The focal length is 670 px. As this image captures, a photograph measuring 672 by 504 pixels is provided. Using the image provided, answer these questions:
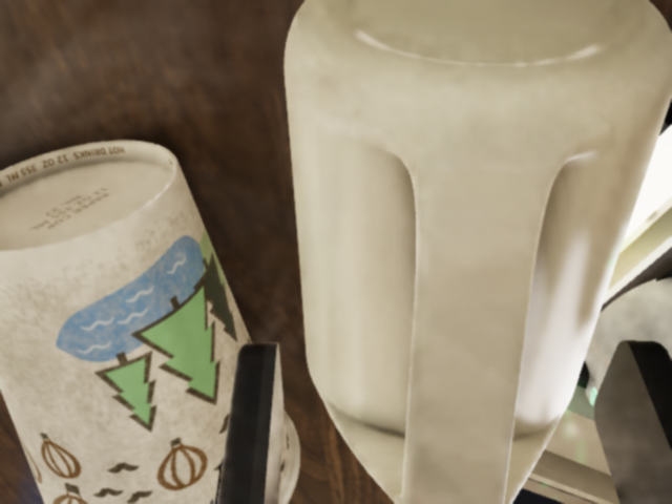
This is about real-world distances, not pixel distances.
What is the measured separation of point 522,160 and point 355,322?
60mm

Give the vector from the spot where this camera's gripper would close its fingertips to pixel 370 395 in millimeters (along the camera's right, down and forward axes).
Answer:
(-10, 16, 46)

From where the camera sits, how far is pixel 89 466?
180mm

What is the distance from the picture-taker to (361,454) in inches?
6.11

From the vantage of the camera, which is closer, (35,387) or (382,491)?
(35,387)

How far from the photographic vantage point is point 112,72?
0.617 feet

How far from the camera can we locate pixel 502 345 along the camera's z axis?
0.112m

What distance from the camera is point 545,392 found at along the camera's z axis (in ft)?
0.527

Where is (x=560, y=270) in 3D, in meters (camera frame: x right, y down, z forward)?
(0.044, 0.004, 0.132)

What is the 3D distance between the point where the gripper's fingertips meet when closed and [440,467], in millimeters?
20

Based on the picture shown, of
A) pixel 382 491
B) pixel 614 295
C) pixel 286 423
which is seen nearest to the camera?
pixel 286 423

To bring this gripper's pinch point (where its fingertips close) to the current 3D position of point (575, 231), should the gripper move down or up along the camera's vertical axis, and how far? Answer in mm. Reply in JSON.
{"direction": "up", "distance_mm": 22}

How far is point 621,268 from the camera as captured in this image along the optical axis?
550 mm

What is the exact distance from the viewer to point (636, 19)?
0.126 metres

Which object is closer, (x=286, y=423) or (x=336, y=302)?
(x=336, y=302)

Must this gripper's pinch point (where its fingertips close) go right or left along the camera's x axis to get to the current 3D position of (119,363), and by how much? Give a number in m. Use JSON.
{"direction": "left", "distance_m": 0.072}

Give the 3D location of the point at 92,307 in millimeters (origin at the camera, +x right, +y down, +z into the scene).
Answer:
(-58, 13, 160)

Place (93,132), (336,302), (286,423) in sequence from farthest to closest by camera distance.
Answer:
(286,423) > (93,132) > (336,302)

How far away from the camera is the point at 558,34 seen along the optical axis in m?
0.125

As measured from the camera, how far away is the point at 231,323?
197mm

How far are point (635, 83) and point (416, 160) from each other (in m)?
0.041

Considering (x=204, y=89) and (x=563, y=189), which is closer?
(x=563, y=189)

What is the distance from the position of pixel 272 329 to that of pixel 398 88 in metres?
0.157

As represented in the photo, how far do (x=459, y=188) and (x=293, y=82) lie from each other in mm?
44

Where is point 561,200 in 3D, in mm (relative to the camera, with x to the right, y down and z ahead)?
(40, -9, 119)

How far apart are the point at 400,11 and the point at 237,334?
107mm
